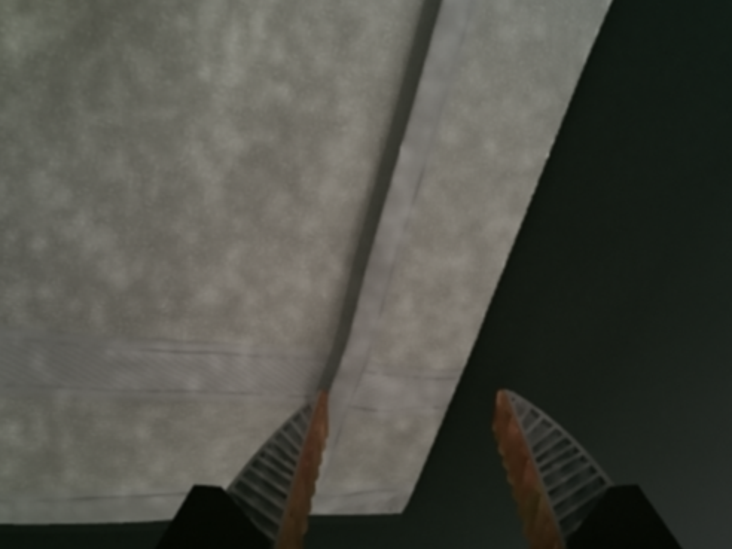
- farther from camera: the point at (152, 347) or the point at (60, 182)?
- the point at (152, 347)
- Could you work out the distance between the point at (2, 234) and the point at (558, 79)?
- roughly 18.3 centimetres
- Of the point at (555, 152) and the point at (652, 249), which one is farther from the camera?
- the point at (652, 249)
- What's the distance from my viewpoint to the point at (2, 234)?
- roughly 13.5 centimetres
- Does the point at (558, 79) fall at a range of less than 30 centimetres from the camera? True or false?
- true
